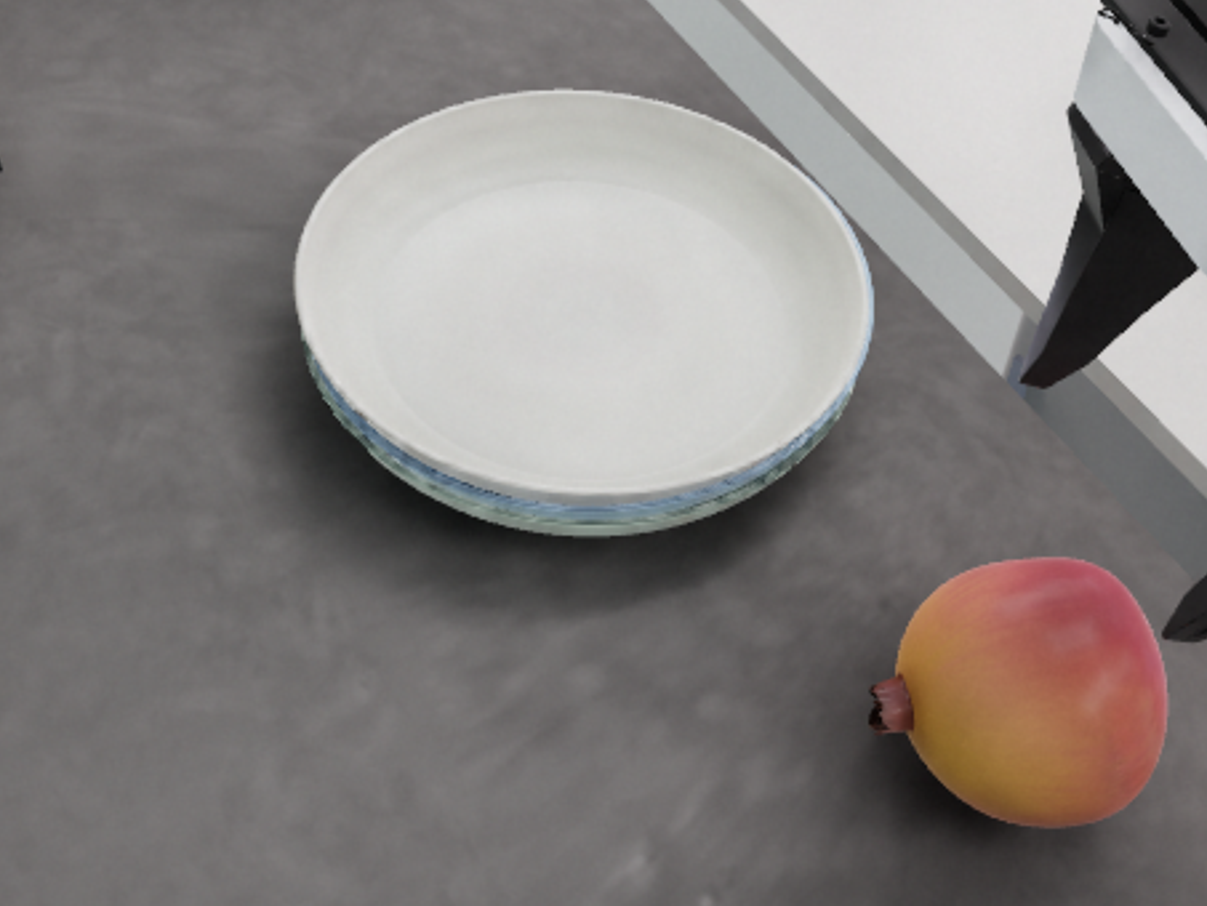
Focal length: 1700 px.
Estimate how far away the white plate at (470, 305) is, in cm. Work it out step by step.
Real size ≈ 19.8 cm
Edge pixels: (296, 298), (867, 298)
Apparent size = 867 − 296 = 571 px
Depth = focal length × real size ÷ apparent size = 1700 × 19.8 ÷ 571 = 58.9 cm
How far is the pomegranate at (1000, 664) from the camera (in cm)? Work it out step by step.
Real size ≈ 7.8 cm
Edge pixels: (914, 613), (1158, 760)
Apparent size = √((1158 − 914)² + (760 − 613)²) = 285 px
Depth = focal length × real size ÷ apparent size = 1700 × 7.8 ÷ 285 = 46.5 cm
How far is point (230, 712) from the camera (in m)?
0.505
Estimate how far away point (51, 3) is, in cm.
73.3
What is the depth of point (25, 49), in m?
0.710
